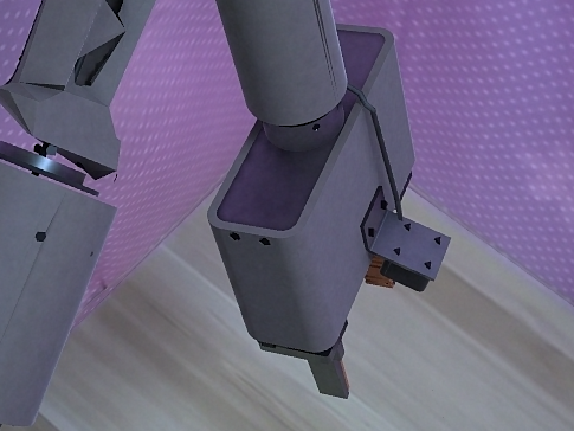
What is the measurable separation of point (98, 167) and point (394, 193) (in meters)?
0.172

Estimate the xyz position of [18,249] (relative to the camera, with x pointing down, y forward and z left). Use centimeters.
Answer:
(1.3, 49.2, 9.9)

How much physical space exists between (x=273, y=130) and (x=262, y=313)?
3.37 inches

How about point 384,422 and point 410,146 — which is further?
point 384,422

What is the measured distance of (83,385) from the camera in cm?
105.8

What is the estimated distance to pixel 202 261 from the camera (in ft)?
3.662

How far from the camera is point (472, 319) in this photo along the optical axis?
43.35 inches

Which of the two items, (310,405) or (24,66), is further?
(310,405)

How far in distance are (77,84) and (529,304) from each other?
2.119 ft

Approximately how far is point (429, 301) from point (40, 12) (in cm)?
64.6

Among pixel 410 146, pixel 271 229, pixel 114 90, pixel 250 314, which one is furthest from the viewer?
pixel 410 146

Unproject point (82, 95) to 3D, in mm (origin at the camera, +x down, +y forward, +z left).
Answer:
(-47, 523, 80)

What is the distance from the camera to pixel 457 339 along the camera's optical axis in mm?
1092

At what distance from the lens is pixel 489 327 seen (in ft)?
3.603

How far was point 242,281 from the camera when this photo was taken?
1.992 ft

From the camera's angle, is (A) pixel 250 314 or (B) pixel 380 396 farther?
(B) pixel 380 396

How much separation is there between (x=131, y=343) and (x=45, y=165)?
1.909 ft

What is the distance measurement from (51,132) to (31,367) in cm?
9.0

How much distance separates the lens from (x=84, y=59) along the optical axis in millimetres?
547

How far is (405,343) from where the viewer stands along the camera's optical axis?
1.088 m

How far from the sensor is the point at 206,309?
109.5 cm

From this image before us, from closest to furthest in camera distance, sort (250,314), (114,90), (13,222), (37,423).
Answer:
(13,222) → (114,90) → (250,314) → (37,423)

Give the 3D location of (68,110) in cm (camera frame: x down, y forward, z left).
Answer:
(-4.0, 51.4, 8.4)
